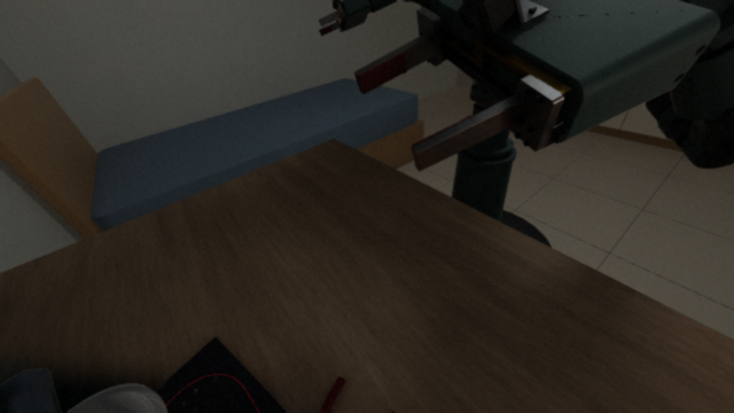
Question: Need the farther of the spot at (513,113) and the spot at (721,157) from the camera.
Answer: The spot at (721,157), it's more distant.

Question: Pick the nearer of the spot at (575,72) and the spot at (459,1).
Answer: That's the spot at (575,72).

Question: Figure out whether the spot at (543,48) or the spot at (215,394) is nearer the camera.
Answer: Closer: the spot at (543,48)

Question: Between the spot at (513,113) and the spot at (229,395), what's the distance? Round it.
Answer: Around 35 cm.

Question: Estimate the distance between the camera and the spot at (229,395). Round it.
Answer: It's roughly 28 cm from the lens.

